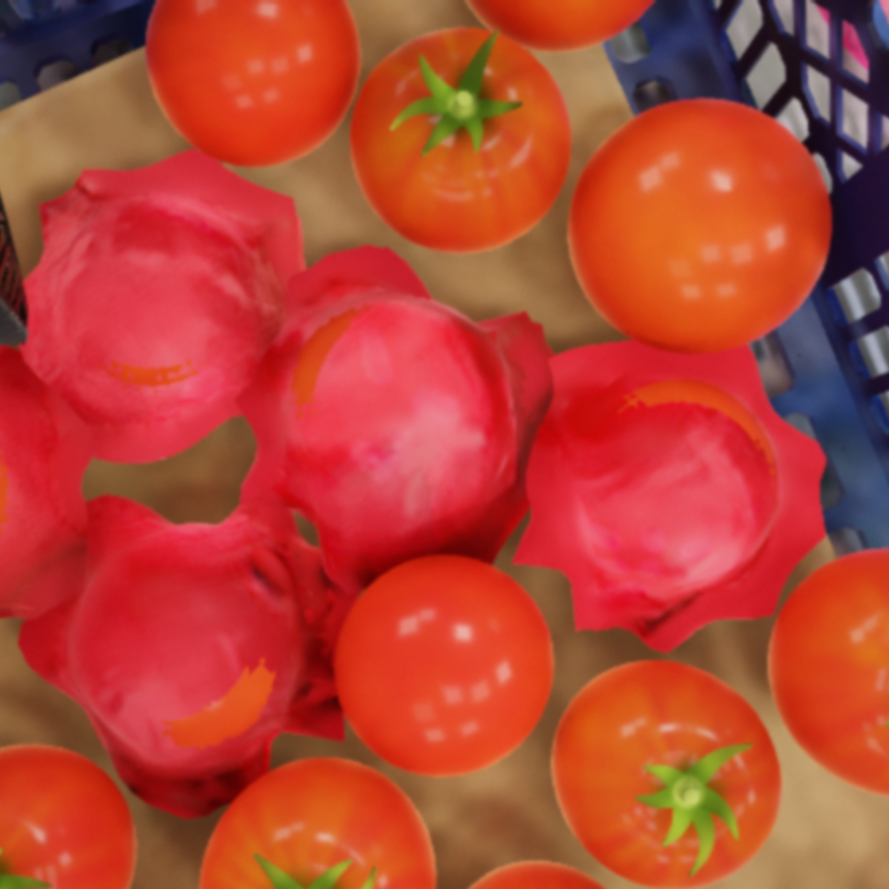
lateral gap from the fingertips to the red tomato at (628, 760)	right 11.1 centimetres
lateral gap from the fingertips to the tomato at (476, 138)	right 7.5 centimetres
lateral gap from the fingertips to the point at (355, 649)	right 4.0 centimetres
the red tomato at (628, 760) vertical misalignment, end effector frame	down 3.4 centimetres
